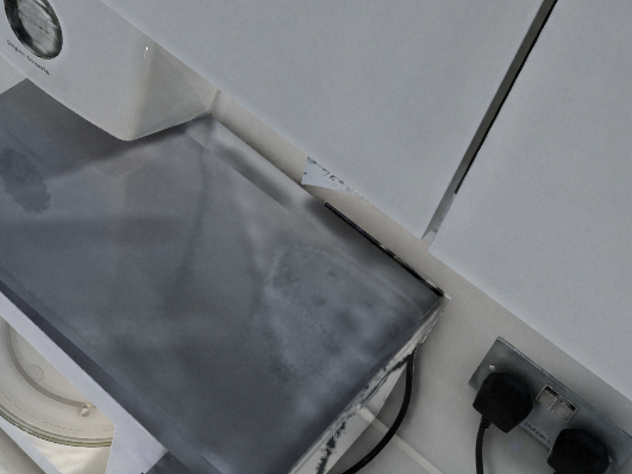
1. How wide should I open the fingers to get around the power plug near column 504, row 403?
5 cm.
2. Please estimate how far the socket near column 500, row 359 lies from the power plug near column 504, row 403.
4 cm.
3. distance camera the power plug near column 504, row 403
99 cm.
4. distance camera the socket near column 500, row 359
100 cm.
